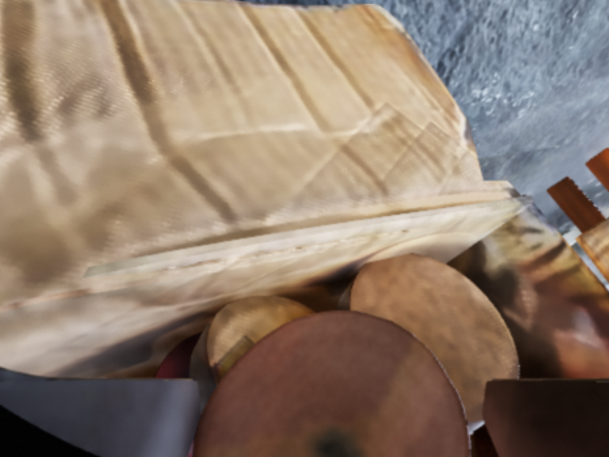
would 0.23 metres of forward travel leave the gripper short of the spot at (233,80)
no
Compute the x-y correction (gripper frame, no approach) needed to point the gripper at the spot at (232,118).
0.040 metres left; 0.061 metres up
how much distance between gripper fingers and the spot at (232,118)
0.105 metres
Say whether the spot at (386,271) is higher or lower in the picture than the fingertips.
higher
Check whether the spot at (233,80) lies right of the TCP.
no
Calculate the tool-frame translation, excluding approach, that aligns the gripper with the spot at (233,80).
0.044 metres left; 0.074 metres up
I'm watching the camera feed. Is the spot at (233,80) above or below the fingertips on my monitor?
above
